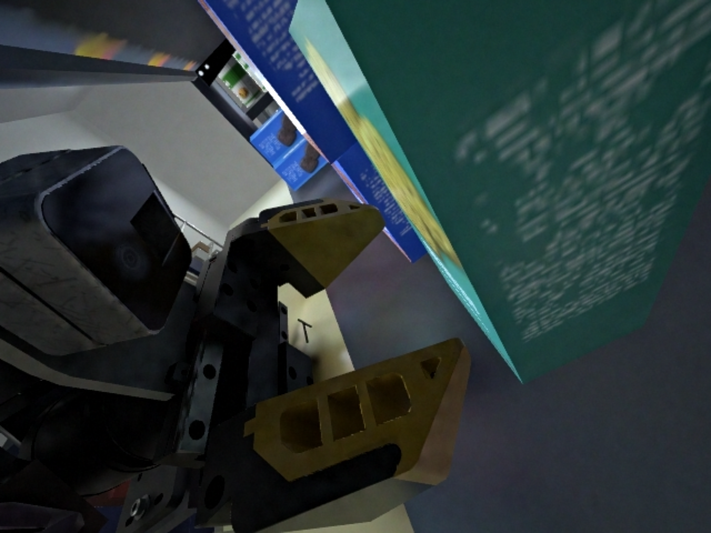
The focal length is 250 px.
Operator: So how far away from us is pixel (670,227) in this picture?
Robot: 0.071 meters.
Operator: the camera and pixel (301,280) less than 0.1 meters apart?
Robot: No.
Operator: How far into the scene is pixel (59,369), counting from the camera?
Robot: 0.067 meters.
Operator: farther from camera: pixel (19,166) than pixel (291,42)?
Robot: No.
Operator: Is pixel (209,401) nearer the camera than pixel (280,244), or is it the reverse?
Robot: Pixel (209,401).
